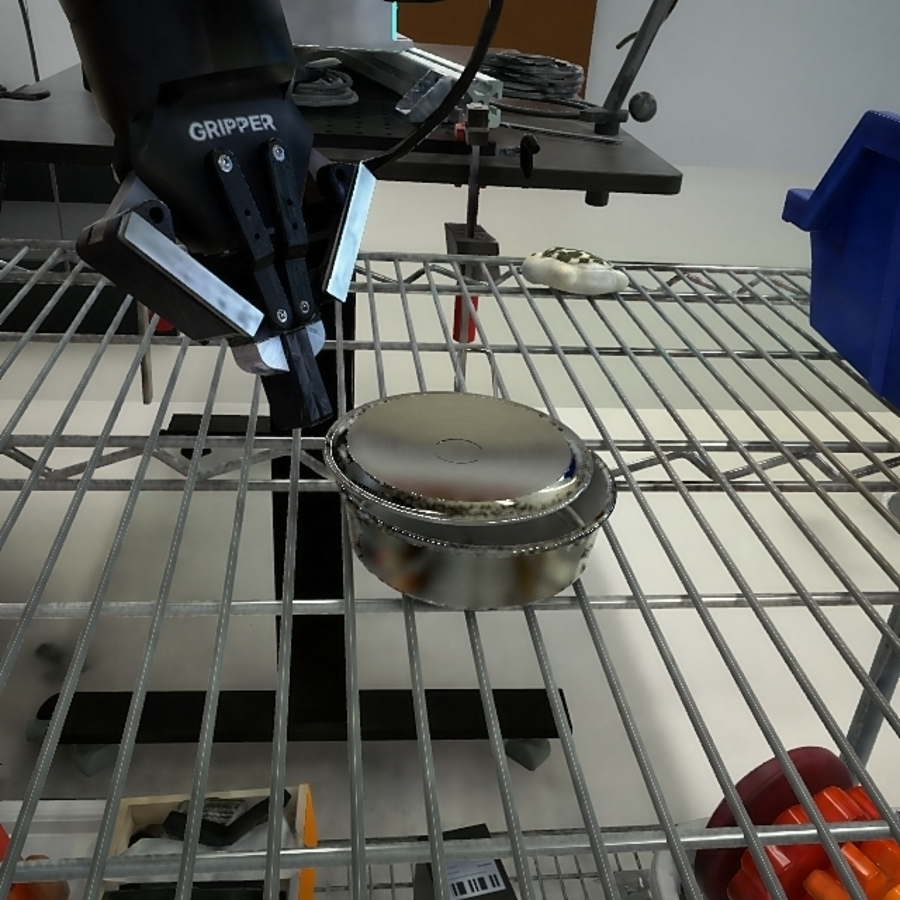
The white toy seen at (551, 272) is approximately 2.8 centimetres in width.
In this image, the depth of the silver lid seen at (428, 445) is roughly 35.4 centimetres.
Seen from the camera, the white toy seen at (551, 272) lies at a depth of 59.8 centimetres.
